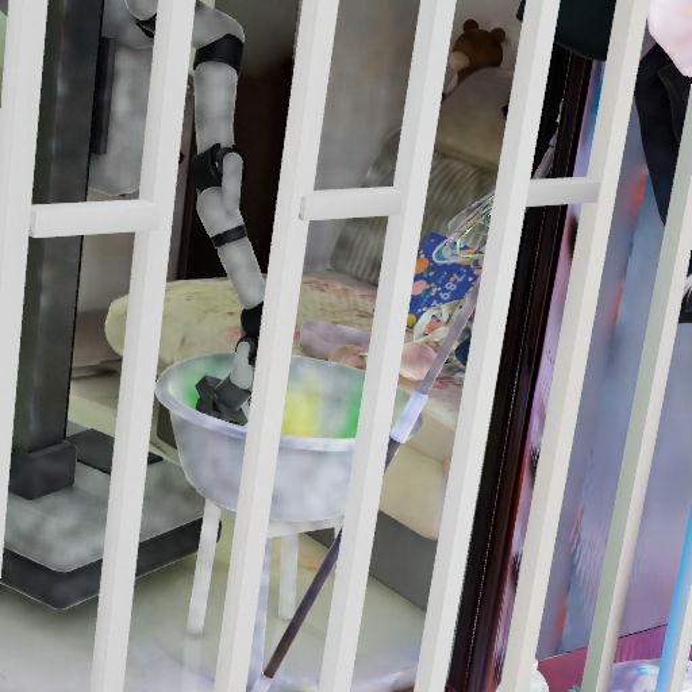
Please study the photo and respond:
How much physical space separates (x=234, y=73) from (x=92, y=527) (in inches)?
34.86

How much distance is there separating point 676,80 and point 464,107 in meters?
1.971

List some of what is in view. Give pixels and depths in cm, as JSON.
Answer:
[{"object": "grey pole", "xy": [471, 302], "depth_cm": 314.2}, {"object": "brown plush doll", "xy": [485, 52], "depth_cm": 457.5}]

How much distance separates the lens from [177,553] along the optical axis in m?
3.771

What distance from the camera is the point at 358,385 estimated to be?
357.9cm

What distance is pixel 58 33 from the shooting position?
11.044ft

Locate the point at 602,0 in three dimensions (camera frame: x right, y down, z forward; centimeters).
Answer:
(33.9, -45.7, 251.1)

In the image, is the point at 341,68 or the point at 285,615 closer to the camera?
the point at 285,615

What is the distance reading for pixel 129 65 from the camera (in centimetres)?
348.2

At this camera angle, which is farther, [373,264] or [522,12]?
[373,264]

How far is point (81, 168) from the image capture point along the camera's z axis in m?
3.504

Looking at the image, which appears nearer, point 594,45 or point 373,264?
point 594,45

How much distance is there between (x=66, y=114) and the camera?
342.9 centimetres

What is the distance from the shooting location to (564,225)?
10.113ft

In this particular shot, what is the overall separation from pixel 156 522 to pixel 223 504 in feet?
1.341

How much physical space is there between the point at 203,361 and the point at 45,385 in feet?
1.026

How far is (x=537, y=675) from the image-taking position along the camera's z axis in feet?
10.602

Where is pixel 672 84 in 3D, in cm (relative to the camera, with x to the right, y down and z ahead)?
(44.8, -35.9, 260.6)
